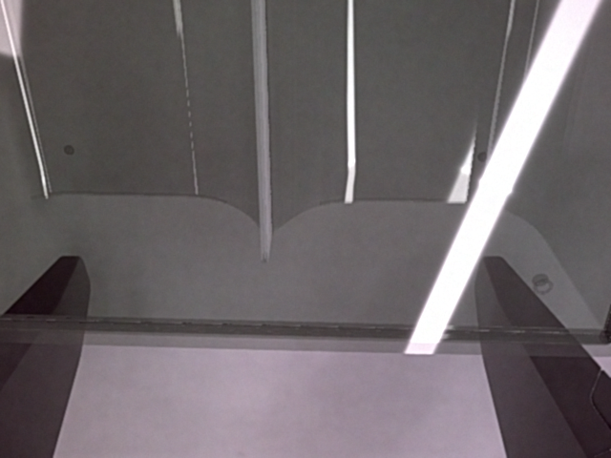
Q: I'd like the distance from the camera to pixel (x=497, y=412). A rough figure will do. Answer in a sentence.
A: The distance between the camera and pixel (x=497, y=412) comes out to 14 cm.
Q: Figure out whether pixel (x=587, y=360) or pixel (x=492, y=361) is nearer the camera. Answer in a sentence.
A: In the depth comparison of pixel (x=492, y=361) and pixel (x=587, y=360), the closer one is pixel (x=587, y=360).
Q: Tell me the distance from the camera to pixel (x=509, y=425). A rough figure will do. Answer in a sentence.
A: From the viewpoint of this photo, pixel (x=509, y=425) is 13 cm away.
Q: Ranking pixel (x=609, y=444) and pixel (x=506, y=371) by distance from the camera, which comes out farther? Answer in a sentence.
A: Of pixel (x=609, y=444) and pixel (x=506, y=371), the camera is farther from pixel (x=506, y=371).
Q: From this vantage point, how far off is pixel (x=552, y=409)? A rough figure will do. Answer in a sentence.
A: The distance between the lens and pixel (x=552, y=409) is 11 cm.
